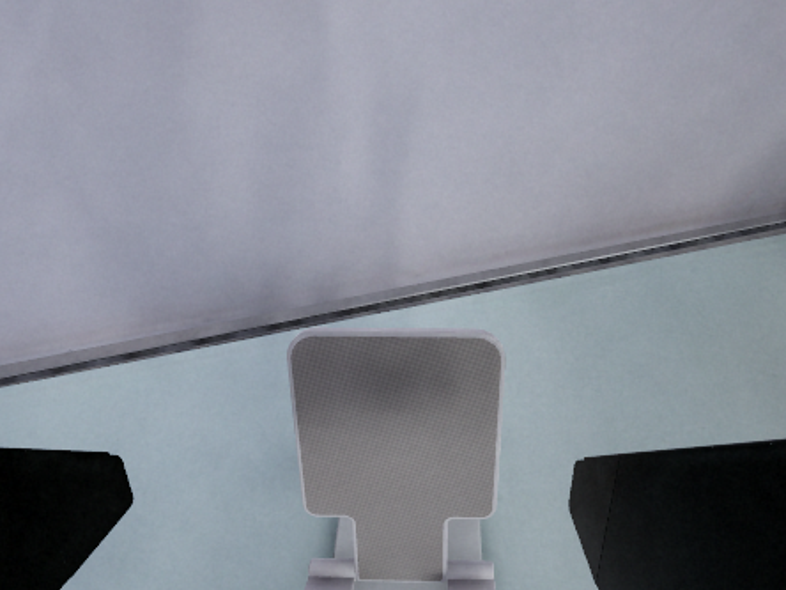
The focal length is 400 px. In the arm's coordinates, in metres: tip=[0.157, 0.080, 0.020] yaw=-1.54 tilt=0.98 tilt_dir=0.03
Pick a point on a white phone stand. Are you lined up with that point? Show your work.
White phone stand: pixel (392, 395)
Spot straight below the gripper: (383, 523)
Offset right in the image ≈ 0.005 m
Offset up in the image ≈ 0.028 m
Image right, in the arm's axes = (cos(yaw), sin(yaw)) = (cos(-1.54), sin(-1.54)) = (0.031, -1.000)
Image up, in the arm's axes = (-sin(yaw), cos(yaw)) = (1.000, 0.031)
Move = offset right × image right + offset up × image up = 0.005 × (0.031, -1.000) + 0.028 × (1.000, 0.031) = (0.028, -0.004) m
Target = tip + move = (0.157, 0.080) + (0.028, -0.004) = (0.185, 0.076) m
Distance to move = √(0.028² + (-0.004)²) = 0.028 m
Lined up (within 0.02 m)? 0.028 ≥ 0.02, so no
